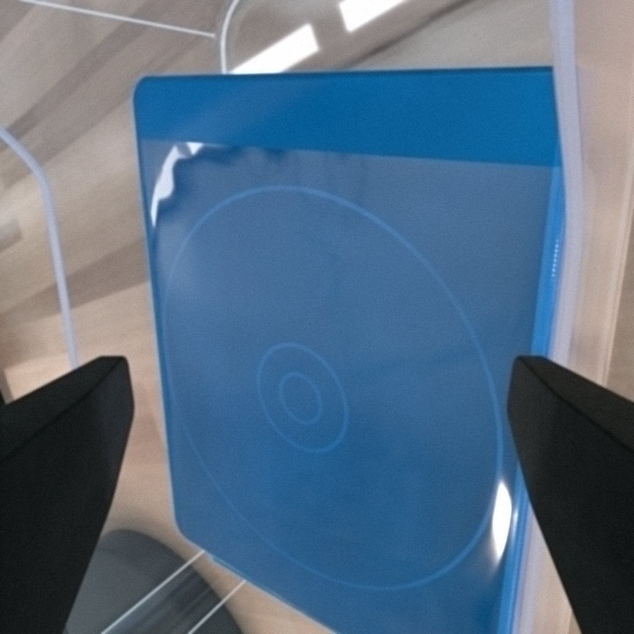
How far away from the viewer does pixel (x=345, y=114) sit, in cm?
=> 14.9
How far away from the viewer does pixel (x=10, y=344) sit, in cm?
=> 38.7
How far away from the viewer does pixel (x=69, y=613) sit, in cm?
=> 7.3
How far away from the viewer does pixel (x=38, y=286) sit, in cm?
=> 34.9
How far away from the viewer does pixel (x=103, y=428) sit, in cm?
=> 8.0
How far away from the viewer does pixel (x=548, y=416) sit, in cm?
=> 7.7
